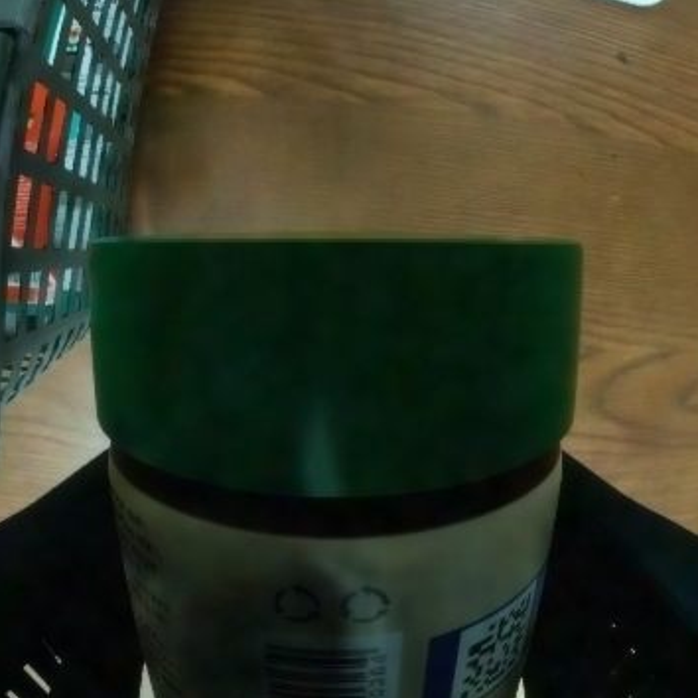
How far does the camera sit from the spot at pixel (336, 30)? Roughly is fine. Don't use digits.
thirty-eight centimetres
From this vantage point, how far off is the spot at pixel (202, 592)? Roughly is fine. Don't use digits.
five centimetres
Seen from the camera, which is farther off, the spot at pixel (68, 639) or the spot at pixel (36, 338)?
the spot at pixel (36, 338)
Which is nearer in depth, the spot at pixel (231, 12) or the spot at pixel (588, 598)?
the spot at pixel (588, 598)
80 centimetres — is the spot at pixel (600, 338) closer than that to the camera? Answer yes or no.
yes
